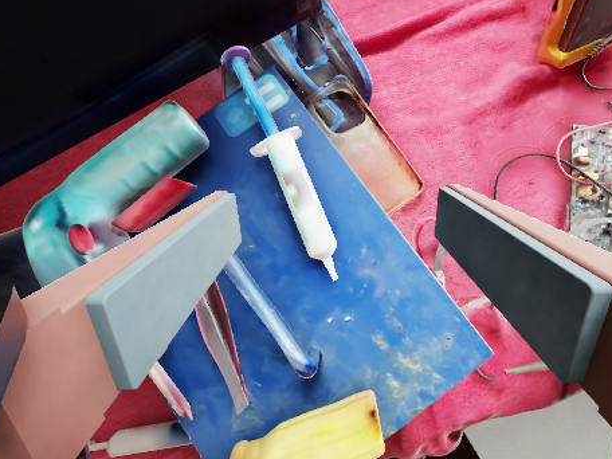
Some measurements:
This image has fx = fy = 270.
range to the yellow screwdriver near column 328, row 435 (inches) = 6.2
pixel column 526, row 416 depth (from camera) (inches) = 24.0
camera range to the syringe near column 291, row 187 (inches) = 6.3
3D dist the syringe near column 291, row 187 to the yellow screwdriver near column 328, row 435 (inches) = 5.4
